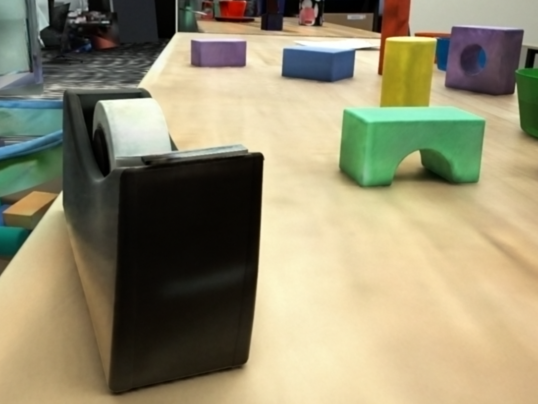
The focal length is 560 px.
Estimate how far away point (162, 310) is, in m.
0.139
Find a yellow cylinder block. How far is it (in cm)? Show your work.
Location: (409, 91)
Edge pixels: (382, 70), (432, 75)
Span in the image = sqrt((432 - 382)^2 + (75 - 70)^2) = 50 px
Actual span ≈ 3.8 cm
Distance = focal length * actual span / span in the image = 560 * 3.8 / 50 = 42.6 cm
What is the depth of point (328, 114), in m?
0.524
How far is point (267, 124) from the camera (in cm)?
47.3
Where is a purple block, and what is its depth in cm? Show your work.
Location: (466, 74)
Edge pixels: (448, 54), (519, 63)
Span in the image = sqrt((519 - 448)^2 + (63 - 54)^2) = 72 px
Actual span ≈ 8.3 cm
Distance = focal length * actual span / span in the image = 560 * 8.3 / 72 = 64.6 cm
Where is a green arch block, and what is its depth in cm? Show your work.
Location: (367, 150)
Edge pixels: (340, 147), (482, 145)
Span in the image = sqrt((482 - 340)^2 + (147 - 145)^2) = 142 px
Actual span ≈ 8.3 cm
Distance = focal length * actual span / span in the image = 560 * 8.3 / 142 = 32.7 cm
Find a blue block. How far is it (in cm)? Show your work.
Location: (295, 57)
Edge pixels: (282, 60), (354, 66)
Span in the image = sqrt((354 - 282)^2 + (66 - 60)^2) = 72 px
Actual span ≈ 10.1 cm
Distance = focal length * actual span / span in the image = 560 * 10.1 / 72 = 78.6 cm
